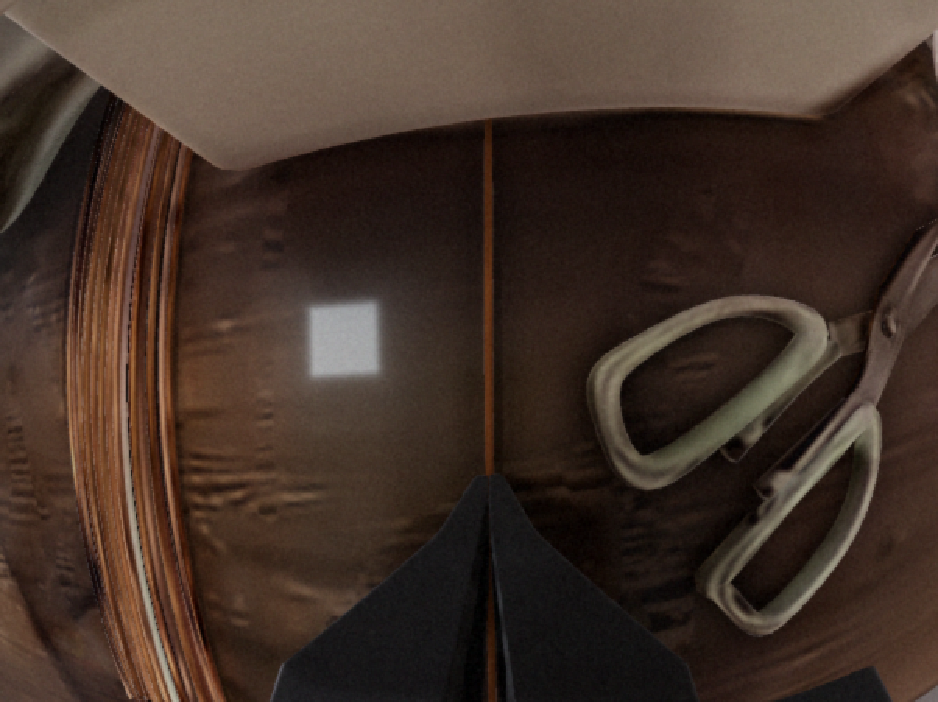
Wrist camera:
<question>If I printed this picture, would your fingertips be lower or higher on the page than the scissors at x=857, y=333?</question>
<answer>Lower.</answer>
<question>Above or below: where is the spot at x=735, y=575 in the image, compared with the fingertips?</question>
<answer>Below.</answer>
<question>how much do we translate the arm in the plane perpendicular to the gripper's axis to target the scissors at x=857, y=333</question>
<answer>11.9 cm to the right / 3.5 cm up.</answer>
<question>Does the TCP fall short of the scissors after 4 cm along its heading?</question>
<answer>No.</answer>
